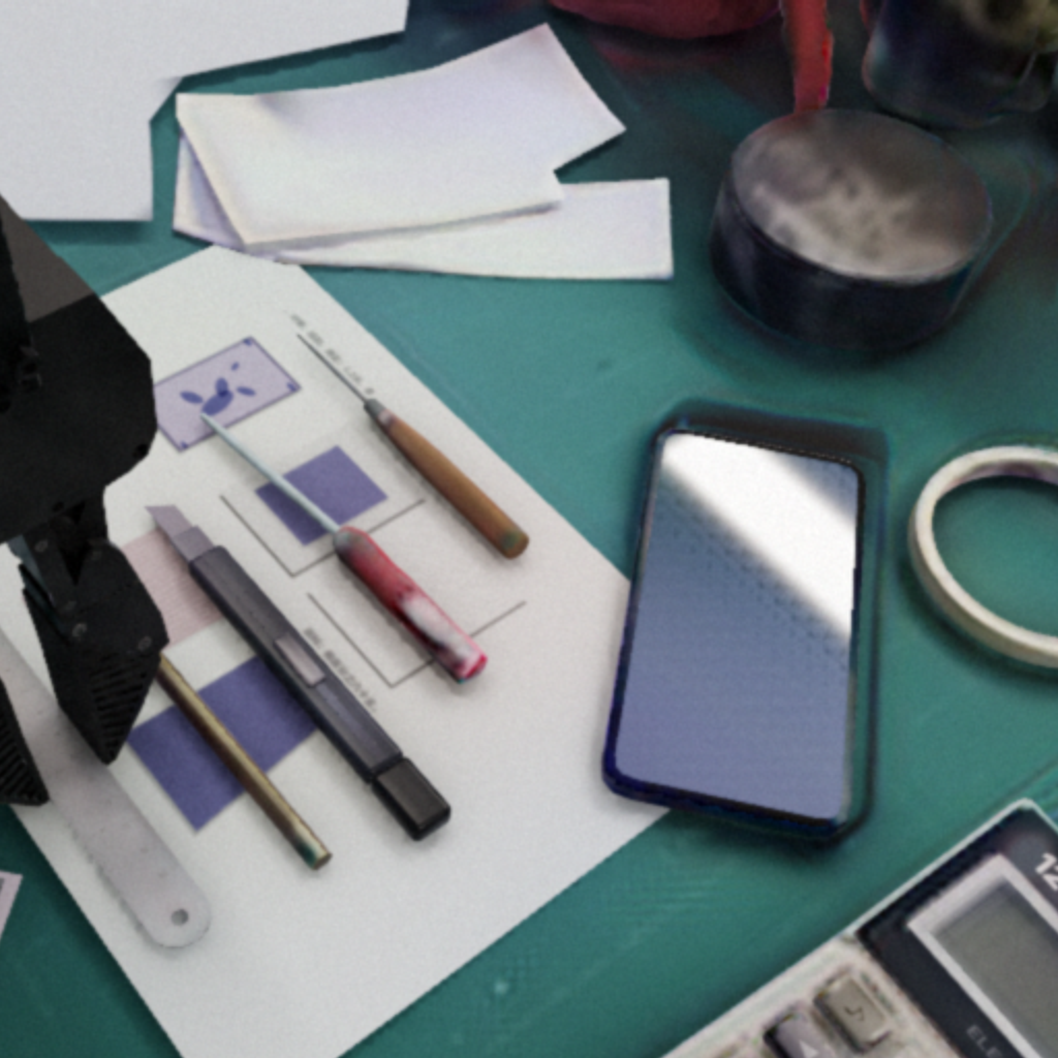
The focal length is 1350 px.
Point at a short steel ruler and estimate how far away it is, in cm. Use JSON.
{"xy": [104, 835], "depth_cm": 40.0}
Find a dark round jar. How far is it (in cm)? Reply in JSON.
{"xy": [837, 321], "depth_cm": 52.4}
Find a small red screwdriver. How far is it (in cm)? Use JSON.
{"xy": [381, 569], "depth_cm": 44.9}
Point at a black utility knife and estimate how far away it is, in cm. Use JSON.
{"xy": [267, 635], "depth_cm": 43.8}
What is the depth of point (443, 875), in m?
0.404
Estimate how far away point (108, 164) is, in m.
0.568
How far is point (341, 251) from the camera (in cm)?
55.3
